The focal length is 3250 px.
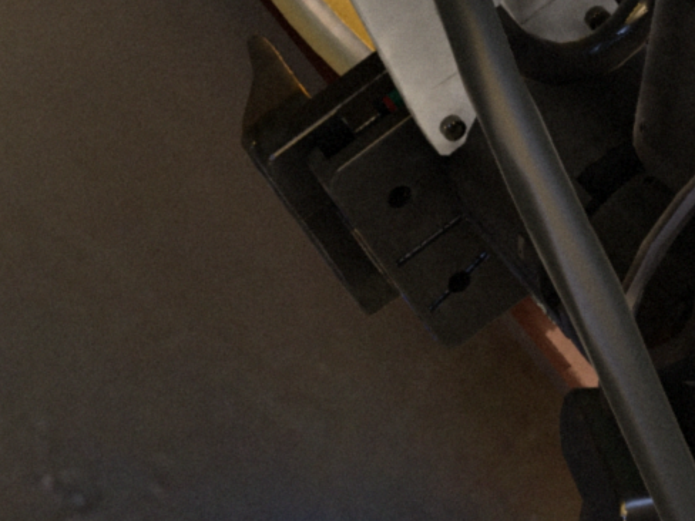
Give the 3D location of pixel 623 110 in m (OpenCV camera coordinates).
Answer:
(0.059, -0.032, 0.696)

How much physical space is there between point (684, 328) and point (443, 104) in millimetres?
106

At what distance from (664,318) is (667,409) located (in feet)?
0.329

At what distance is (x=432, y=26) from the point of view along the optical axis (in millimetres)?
710

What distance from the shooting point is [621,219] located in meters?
0.673

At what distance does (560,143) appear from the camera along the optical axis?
0.696m

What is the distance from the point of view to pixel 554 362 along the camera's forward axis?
1029 millimetres

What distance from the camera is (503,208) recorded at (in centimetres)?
70.8

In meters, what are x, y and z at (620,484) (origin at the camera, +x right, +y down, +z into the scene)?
(0.050, 0.041, 0.593)

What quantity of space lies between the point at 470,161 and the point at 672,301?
8.3 centimetres

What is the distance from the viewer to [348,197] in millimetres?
724

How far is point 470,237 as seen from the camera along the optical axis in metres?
0.744

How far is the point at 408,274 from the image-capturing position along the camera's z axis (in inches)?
29.22

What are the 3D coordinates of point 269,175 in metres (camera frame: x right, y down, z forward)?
(-0.018, -0.019, 0.736)

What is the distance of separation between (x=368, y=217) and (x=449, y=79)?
0.039 meters

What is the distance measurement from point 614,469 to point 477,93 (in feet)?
0.264

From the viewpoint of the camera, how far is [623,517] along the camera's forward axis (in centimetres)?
59.0
